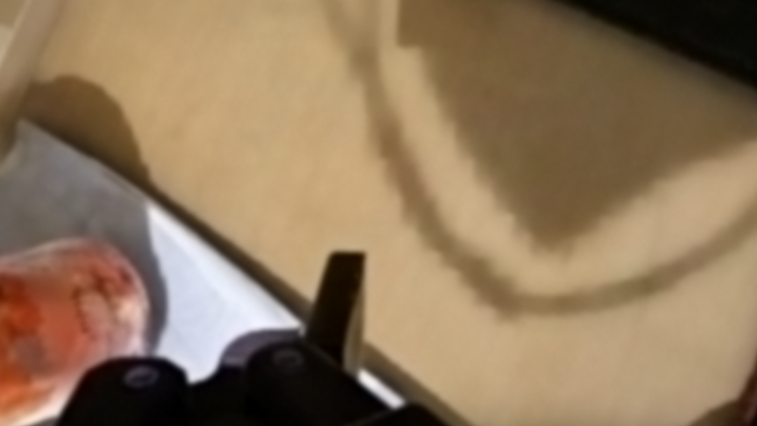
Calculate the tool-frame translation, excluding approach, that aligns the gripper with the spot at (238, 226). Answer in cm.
11 cm left; 5 cm down
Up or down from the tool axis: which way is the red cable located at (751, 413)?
down
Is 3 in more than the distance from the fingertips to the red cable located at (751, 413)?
no
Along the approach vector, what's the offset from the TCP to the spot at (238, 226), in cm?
14 cm
